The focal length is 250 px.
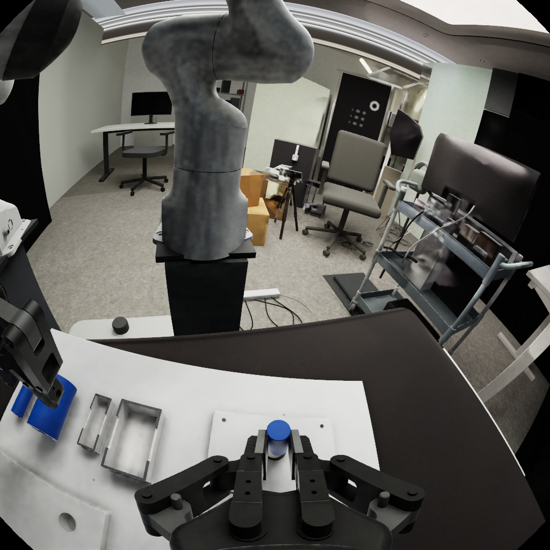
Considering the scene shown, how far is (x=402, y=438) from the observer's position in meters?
0.209

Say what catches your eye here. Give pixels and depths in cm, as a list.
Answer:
- chair [337, 199]: 182.1 cm
- cart [464, 269]: 98.4 cm
- monitor [502, 207]: 75.5 cm
- blue peg [274, 438]: 14.3 cm
- table [542, 274]: 75.2 cm

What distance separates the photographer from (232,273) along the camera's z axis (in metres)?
0.430

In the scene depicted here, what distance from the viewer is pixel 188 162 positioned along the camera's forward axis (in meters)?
0.315

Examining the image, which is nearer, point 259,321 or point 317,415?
point 317,415

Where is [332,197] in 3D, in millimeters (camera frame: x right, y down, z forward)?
(439, -586, 1823)

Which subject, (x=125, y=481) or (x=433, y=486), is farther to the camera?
(x=433, y=486)

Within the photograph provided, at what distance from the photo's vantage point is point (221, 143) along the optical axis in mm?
305

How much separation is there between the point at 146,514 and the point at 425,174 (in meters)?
1.540

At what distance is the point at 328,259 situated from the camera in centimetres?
201.7

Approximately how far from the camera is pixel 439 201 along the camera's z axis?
3.621 feet

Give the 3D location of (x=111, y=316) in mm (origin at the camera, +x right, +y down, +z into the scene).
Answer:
(-878, 224, 1151)

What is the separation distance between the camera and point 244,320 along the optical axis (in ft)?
4.391

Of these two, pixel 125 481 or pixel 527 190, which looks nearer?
pixel 125 481

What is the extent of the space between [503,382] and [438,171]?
1.173 metres

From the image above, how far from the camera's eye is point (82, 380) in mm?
190

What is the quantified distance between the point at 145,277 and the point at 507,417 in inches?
99.59

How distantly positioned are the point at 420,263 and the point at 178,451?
1.303m
